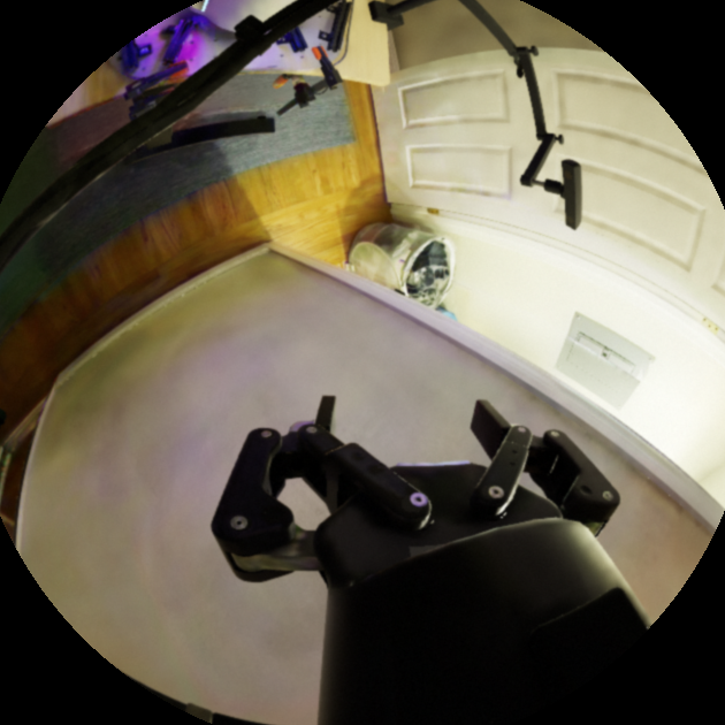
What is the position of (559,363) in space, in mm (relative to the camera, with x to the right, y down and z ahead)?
(1088, 5, 1222)

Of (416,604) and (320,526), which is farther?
(320,526)

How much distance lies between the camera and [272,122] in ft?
2.660

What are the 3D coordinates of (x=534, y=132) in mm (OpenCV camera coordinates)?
(645, -855, 603)

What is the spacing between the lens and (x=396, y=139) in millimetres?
1115

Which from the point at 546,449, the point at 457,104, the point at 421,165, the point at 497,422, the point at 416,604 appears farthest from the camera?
the point at 421,165

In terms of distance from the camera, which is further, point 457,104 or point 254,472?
point 457,104

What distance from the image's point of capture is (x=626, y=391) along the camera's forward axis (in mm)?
898

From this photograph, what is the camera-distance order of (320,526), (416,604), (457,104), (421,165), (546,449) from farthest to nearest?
1. (421,165)
2. (457,104)
3. (546,449)
4. (320,526)
5. (416,604)

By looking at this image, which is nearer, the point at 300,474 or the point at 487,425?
the point at 300,474

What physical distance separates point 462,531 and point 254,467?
2.74 inches

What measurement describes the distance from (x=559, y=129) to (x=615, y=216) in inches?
14.52

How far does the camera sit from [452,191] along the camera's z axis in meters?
1.083

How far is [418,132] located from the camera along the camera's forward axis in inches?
39.09

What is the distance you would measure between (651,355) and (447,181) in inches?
50.28

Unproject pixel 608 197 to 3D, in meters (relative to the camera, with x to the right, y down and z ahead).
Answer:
(0.856, -0.571, 0.535)

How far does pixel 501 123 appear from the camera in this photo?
0.676 meters

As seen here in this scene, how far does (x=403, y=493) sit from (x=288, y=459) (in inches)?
2.10

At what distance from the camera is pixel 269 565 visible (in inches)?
2.39

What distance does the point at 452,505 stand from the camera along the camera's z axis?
74mm

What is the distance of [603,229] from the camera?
61.9 centimetres

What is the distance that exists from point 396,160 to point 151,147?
4.016ft

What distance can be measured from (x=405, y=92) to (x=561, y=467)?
1598mm
